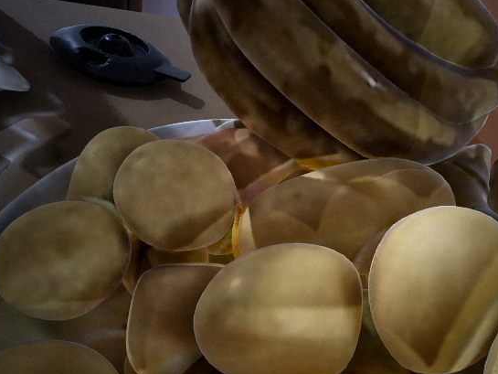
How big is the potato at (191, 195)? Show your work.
Real span ≈ 3.9 cm
Edges: (113, 195), (236, 195)
Apparent span = 236 − 113 = 123 px
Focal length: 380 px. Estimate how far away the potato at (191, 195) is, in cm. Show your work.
Distance = focal length × real span / apparent span = 380 × 3.9 / 123 = 12.0 cm
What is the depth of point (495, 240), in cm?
8.3
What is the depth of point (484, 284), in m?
0.078
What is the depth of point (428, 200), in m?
0.127
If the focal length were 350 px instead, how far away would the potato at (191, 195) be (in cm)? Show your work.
Distance = focal length × real span / apparent span = 350 × 3.9 / 123 = 11.1 cm
